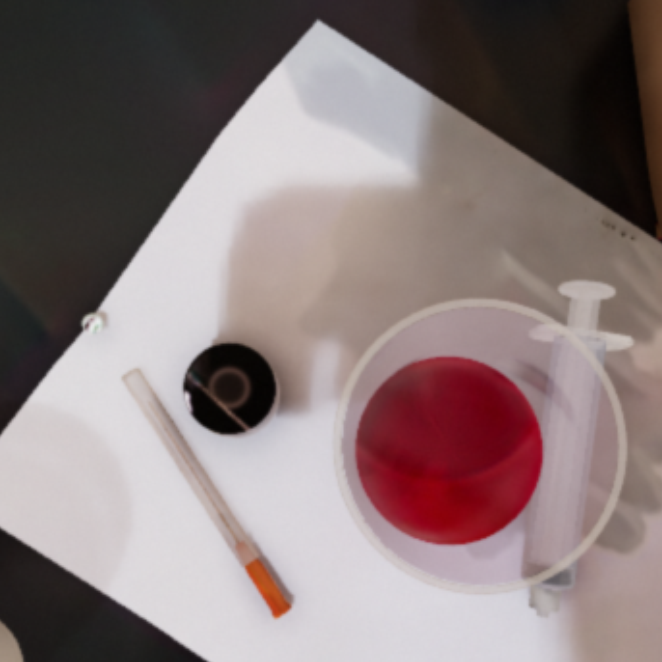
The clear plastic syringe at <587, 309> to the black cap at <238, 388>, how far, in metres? 0.123
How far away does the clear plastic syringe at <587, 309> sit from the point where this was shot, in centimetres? 25.3
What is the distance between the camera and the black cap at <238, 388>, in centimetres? 23.7
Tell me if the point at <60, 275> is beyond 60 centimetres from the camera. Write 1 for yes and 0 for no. 0
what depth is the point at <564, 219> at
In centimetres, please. 27.1
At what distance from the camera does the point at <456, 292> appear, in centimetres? 26.5
